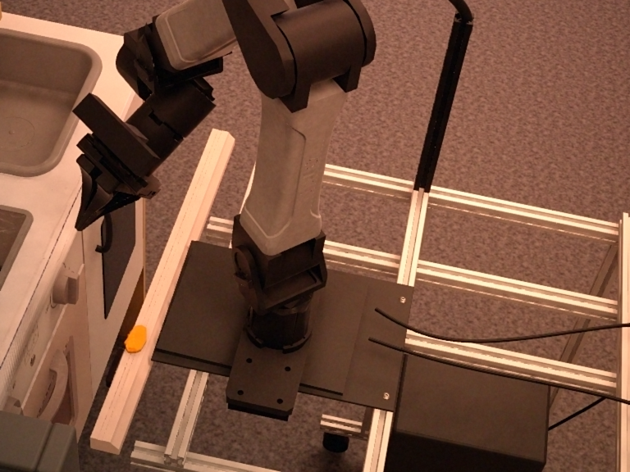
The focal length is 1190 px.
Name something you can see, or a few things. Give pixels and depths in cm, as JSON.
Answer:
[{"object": "oven knob", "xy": [69, 287], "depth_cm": 136.4}]

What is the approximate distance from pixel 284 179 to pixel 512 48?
1726 millimetres

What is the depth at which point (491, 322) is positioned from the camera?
2145 mm

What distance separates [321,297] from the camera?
1.303 meters

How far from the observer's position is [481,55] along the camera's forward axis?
2.645 metres

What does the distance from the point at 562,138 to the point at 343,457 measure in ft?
3.032

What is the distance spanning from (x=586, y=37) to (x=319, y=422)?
1239 mm

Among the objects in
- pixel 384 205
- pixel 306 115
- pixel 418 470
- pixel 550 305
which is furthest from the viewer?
pixel 384 205

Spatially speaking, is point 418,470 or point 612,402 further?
point 612,402

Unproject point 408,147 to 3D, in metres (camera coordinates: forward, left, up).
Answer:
(2.423, -0.189, 0.179)

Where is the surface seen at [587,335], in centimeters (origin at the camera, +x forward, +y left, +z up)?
(160.2, -36.6, -13.4)

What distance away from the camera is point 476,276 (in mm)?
1388

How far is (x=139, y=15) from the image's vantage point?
8.561ft

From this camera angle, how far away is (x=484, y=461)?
5.154 ft

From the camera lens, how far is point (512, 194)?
2.366 meters

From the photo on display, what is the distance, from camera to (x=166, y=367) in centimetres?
200.6

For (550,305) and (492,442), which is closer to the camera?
(550,305)

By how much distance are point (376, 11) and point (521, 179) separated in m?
0.572
